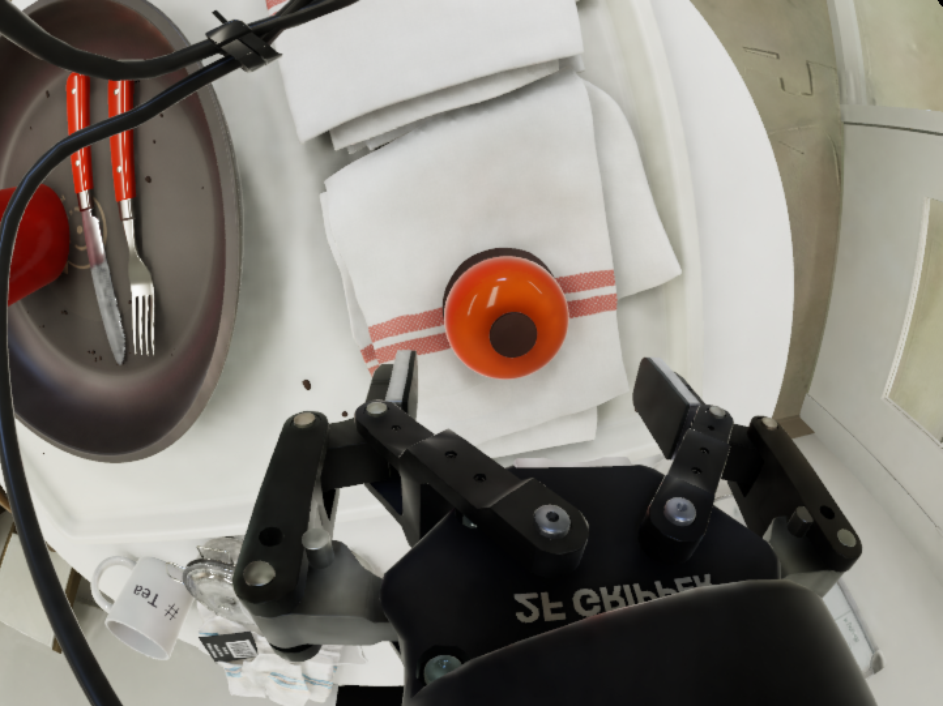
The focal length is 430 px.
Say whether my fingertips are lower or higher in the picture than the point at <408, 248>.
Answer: Lower
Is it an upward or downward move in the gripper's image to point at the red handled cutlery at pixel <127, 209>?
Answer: Up
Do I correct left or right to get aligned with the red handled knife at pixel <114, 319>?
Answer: Left
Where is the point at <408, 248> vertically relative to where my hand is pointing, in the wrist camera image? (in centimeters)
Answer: Up by 3 cm
